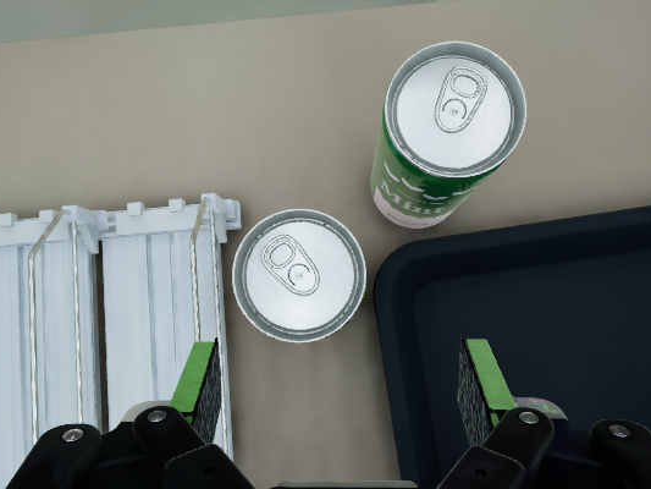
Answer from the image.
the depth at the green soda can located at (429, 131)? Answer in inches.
8.6 in

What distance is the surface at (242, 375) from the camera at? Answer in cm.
34.2 cm

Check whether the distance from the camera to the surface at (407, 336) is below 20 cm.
no

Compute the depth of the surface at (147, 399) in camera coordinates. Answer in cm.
33.0 cm

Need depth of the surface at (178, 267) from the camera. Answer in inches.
13.3 in

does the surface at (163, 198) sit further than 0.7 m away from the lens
no

